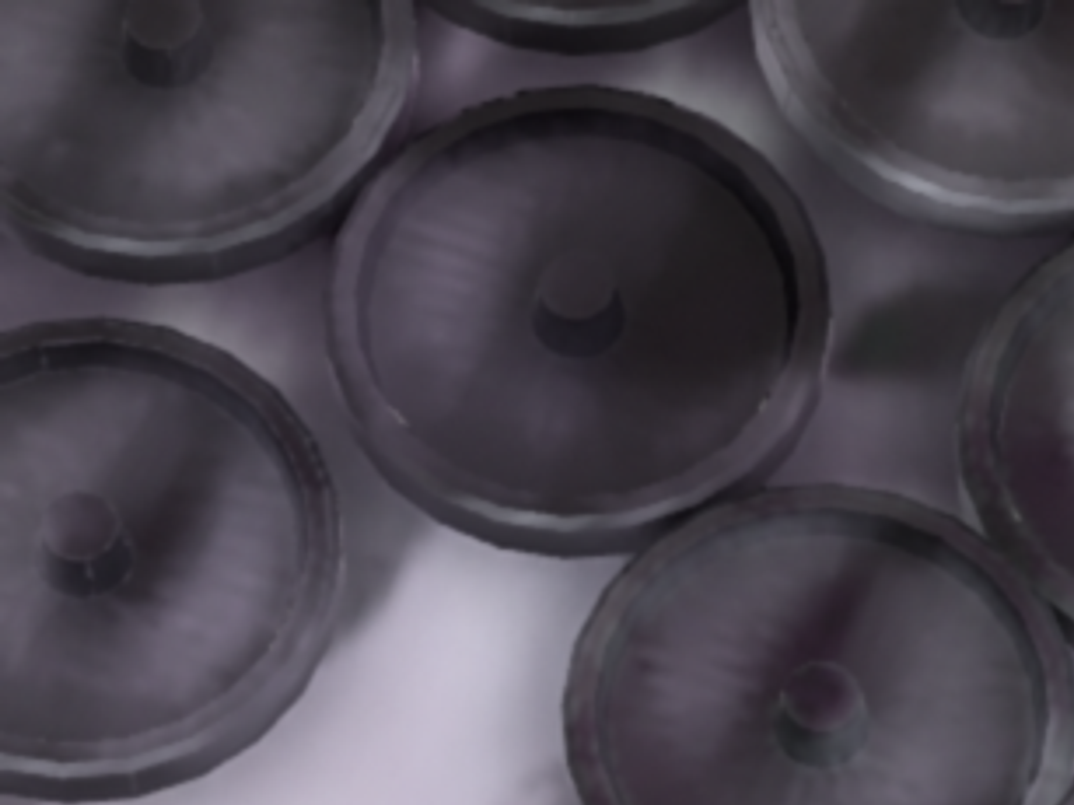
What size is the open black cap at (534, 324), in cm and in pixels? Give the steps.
True span ≈ 3.4 cm
Edge pixels: (325, 341), (828, 302)
Apparent span = √((828 − 325)² + (341 − 302)²) = 505 px
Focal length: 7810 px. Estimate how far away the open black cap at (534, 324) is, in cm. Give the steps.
Depth = focal length × true span ÷ apparent span = 7810 × 3.4 ÷ 505 = 52.6 cm
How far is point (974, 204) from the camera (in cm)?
53.6
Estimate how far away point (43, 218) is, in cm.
53.4
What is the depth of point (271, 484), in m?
0.529
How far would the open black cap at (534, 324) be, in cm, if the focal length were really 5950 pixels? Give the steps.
Depth = focal length × true span ÷ apparent span = 5950 × 3.4 ÷ 505 = 40.1 cm
